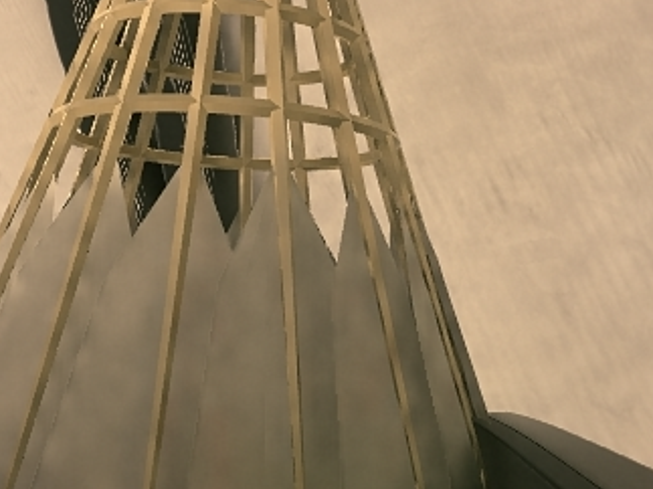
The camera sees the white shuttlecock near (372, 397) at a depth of 7 cm.
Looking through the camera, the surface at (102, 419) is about 6 cm away.
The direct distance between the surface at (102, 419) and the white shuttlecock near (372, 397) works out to 2 cm.
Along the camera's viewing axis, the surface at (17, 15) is 35 cm out.
